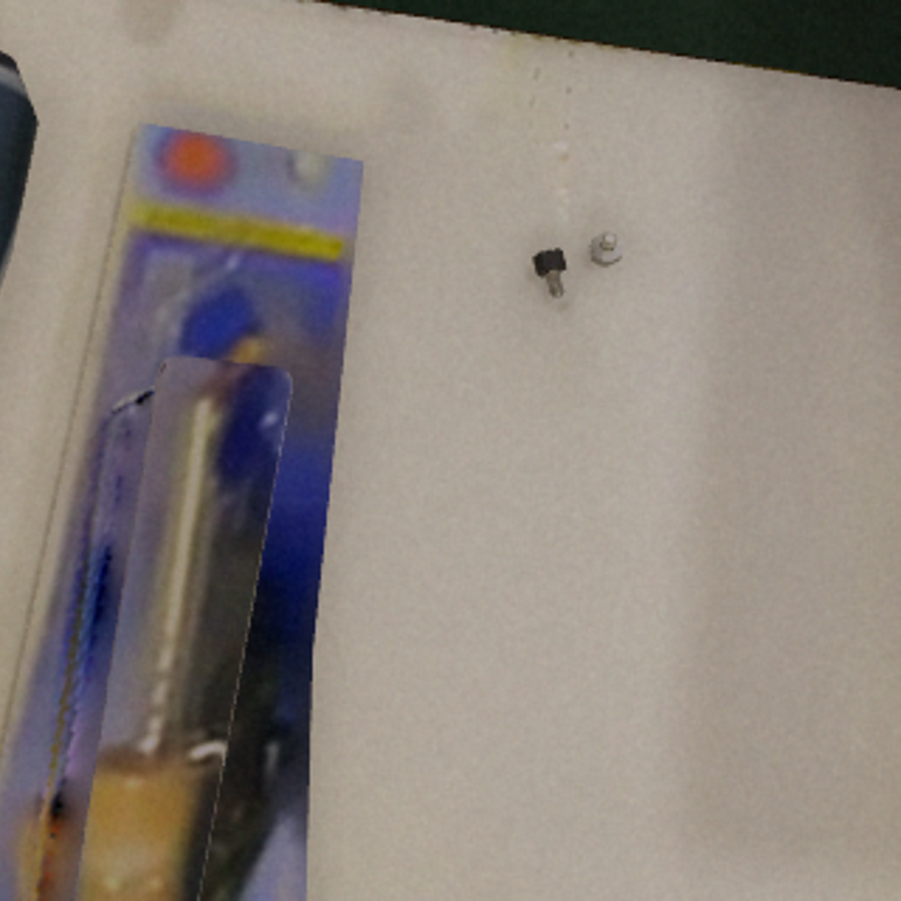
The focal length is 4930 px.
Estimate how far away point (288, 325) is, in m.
1.112
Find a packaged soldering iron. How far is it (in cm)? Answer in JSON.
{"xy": [102, 761], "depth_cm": 106.7}
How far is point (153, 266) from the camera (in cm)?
111.5
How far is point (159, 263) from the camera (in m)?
1.115
